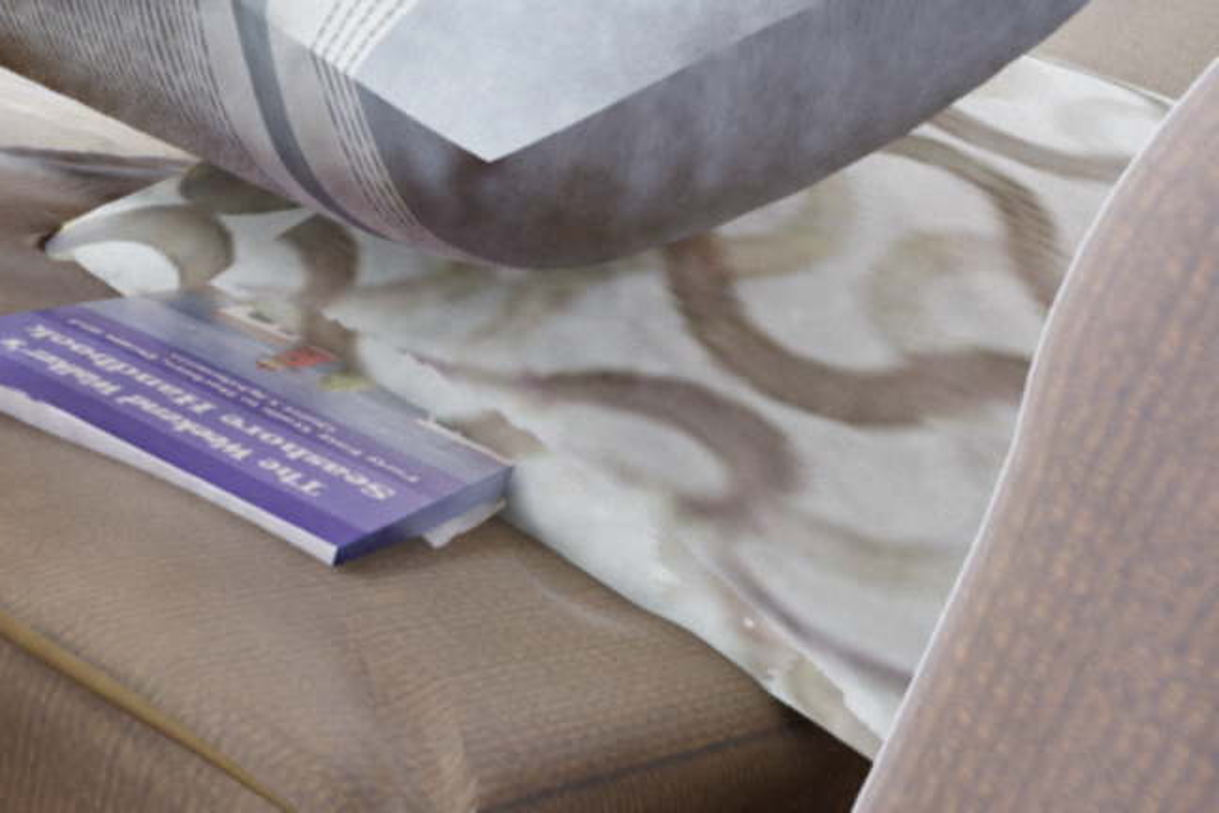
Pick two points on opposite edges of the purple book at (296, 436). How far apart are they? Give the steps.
Real span ~ 16.3 cm
Opposite edges: (30, 312), (480, 523)
Apparent span = sqrt((480 - 30)**2 + (523 - 312)**2) = 497 px
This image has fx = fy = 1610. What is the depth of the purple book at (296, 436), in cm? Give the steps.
Distance from the camera = focal length * real span / apparent span = 1610 * 16.3 / 497 = 52.8 cm
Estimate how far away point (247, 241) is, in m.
0.623
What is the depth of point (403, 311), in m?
0.571
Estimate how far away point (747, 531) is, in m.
0.484
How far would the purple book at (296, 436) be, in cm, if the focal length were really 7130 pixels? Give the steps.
Distance from the camera = focal length * real span / apparent span = 7130 * 16.3 / 497 = 233.8 cm
